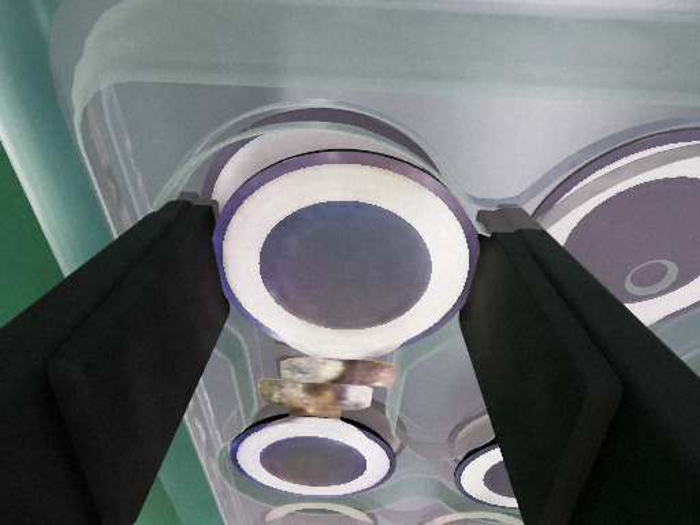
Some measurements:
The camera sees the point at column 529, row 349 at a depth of 2.0 in.
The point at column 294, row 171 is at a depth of 2.5 in.
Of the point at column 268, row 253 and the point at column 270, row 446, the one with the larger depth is the point at column 270, row 446.
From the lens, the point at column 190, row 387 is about 2.5 in away.
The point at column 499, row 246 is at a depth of 2.4 in.
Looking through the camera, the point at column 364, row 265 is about 2.9 in away.
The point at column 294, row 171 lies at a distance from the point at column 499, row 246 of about 1.2 in.
